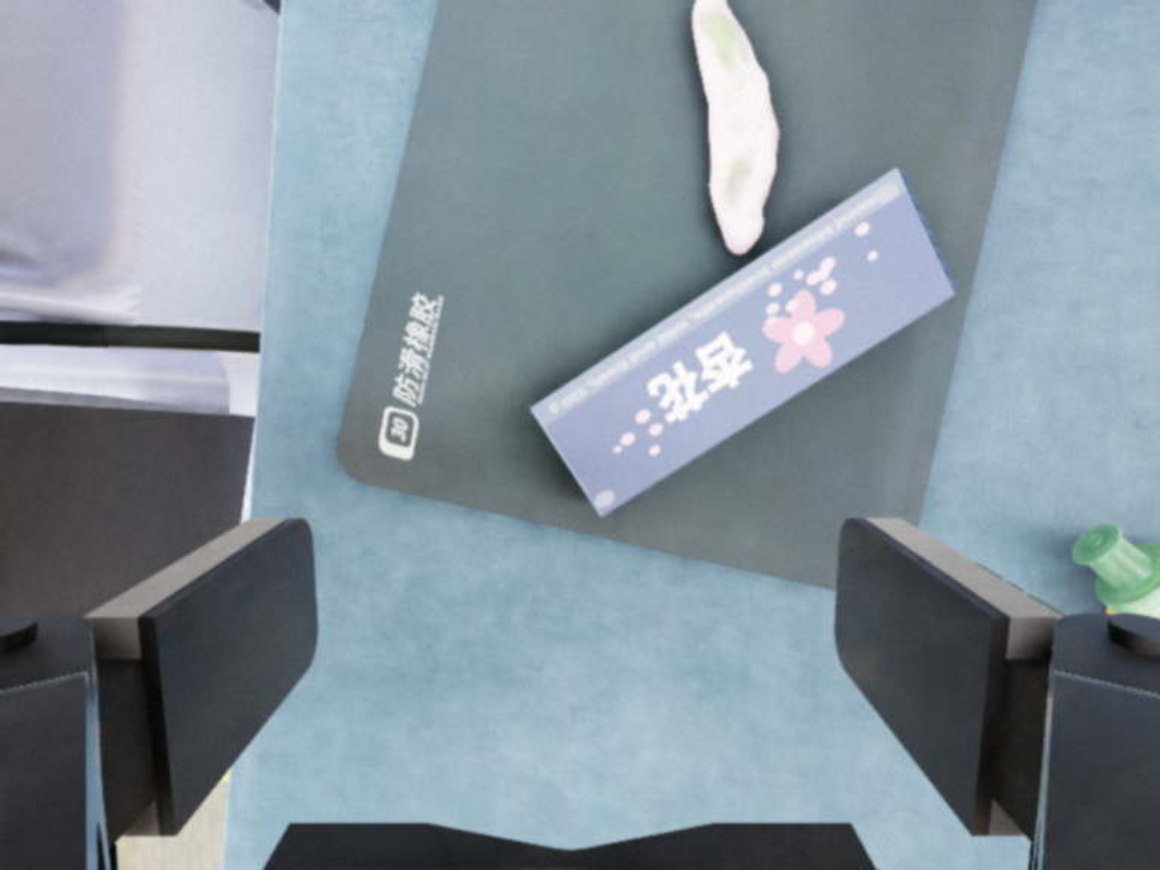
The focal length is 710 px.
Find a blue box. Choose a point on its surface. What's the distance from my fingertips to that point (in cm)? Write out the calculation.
Where the fingertips would meet: pixel (576, 578), depth ≈ 10.5 cm
Blue box: pixel (884, 263), depth ≈ 26.3 cm
Forward = object depth - fingertip depth = 26.3 - 10.5 = 15.8 cm
Right of the fingertips ≈ 11.3 cm
Down from the fingertips ≈ -8.5 cm
Straight-line distance = √(forward² + right² + down²) = √(15.8² + 11.3² + (-8.5)²) = 21.2 cm
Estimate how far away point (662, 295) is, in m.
0.303
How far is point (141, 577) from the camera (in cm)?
50.8
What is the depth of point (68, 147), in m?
0.411
